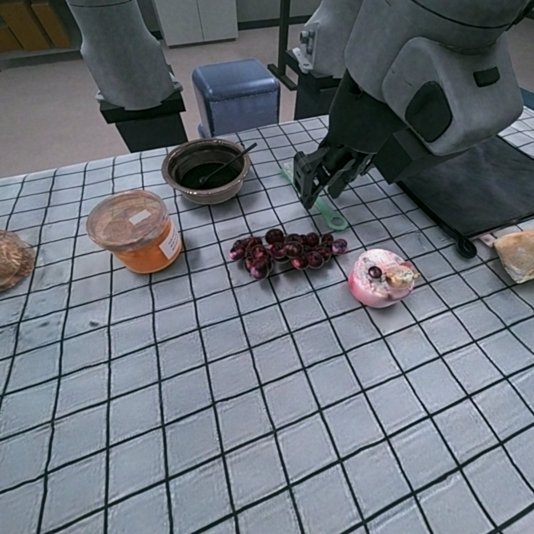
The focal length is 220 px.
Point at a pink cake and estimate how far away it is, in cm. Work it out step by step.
Pixel: (379, 286)
Endpoints: (367, 305), (396, 254)
Span in pixels = √((396 - 367)² + (305 - 254)²) = 59 px
Actual span ≈ 6.8 cm
Distance from the camera = focal length × actual span / span in pixels = 220 × 6.8 / 59 = 25.4 cm
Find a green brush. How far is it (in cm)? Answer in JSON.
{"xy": [327, 214], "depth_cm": 32.9}
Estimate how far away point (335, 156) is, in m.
0.224
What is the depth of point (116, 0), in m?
0.352
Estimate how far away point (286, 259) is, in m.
0.263
